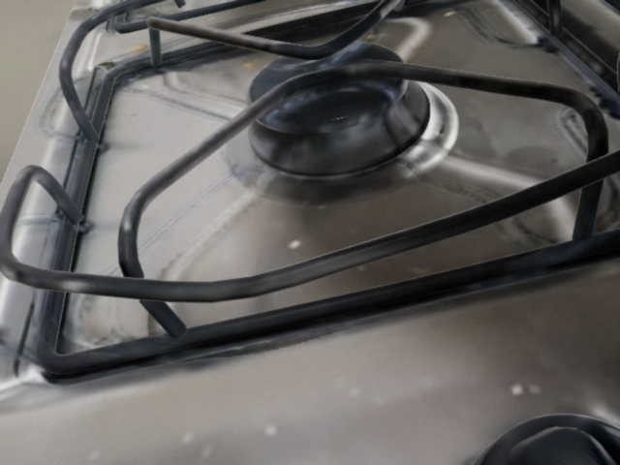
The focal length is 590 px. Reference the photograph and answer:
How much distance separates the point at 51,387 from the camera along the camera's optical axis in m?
0.18

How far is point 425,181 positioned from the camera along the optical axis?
0.23m

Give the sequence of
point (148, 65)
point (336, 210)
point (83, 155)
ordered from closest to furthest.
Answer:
point (336, 210) < point (83, 155) < point (148, 65)

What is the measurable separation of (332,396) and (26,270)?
0.09 meters

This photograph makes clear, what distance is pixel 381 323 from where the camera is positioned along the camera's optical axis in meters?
0.17

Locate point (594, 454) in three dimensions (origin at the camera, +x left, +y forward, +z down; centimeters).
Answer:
(-5.4, 11.3, 4.2)

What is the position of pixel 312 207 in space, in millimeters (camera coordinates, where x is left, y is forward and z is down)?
(-1, 227, -9)

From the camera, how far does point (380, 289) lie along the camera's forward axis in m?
0.18

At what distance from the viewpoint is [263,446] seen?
0.15 metres

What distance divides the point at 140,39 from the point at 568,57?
0.24 metres

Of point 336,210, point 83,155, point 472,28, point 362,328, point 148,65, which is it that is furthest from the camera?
point 148,65

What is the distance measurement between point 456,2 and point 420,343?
0.791 ft

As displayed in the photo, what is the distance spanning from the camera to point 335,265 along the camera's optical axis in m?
0.15

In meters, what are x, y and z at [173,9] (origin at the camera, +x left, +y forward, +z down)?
(0.093, 0.405, -0.152)

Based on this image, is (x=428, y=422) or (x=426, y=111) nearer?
(x=428, y=422)

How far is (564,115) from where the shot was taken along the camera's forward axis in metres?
0.24

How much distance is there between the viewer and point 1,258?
0.17 m

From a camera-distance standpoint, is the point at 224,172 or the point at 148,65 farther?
the point at 148,65

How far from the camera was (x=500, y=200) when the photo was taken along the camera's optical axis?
155 millimetres

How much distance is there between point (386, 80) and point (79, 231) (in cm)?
13.6

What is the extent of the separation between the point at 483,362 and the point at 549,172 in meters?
0.09

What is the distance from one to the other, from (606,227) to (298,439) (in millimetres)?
121

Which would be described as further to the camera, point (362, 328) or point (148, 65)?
point (148, 65)
